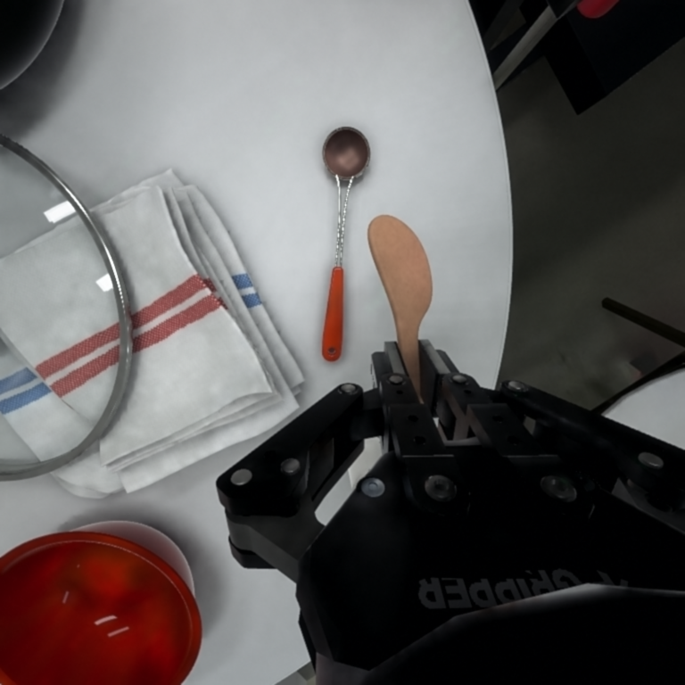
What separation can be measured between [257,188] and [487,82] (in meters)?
0.184

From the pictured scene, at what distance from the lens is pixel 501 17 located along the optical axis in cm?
35.9

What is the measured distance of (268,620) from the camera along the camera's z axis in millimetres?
314

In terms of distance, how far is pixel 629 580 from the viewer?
0.060 meters

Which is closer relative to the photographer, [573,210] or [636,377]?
[573,210]

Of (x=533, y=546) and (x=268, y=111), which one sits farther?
(x=268, y=111)

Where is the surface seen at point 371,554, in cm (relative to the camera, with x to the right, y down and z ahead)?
(0.6, 4.2, 6.6)

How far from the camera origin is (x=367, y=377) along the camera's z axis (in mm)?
277

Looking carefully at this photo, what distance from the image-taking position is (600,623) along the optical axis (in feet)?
0.110

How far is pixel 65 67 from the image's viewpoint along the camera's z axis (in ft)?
0.752

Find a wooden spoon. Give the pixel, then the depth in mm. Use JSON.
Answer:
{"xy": [410, 297], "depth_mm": 154}

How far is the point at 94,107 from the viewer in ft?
0.768

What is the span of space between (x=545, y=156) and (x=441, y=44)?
0.911 m

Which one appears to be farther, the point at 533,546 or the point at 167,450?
the point at 167,450

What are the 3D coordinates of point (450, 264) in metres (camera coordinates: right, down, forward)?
(0.085, -0.062, 0.263)

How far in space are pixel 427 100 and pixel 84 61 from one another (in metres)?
0.240

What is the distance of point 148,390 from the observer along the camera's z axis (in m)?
0.239

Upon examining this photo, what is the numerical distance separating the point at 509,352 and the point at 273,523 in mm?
1089
